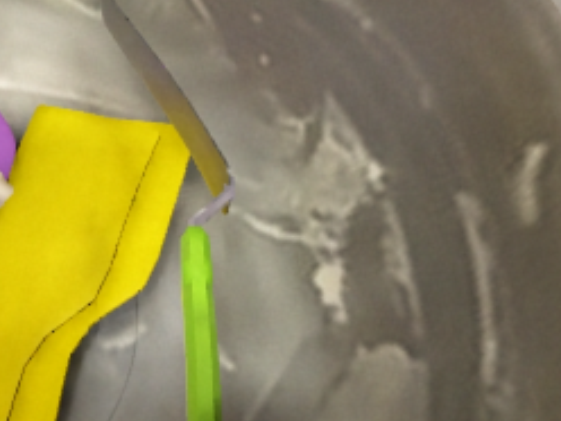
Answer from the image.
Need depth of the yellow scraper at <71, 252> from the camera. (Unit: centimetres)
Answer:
20.4 cm.
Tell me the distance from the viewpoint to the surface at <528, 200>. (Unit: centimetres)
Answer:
15.6 cm.
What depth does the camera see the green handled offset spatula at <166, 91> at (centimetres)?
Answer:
16.7 cm.
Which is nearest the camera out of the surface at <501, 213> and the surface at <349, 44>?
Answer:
The surface at <501, 213>.
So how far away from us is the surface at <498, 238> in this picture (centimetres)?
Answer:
16.1 cm.
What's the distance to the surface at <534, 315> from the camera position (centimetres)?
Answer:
14.8 cm.
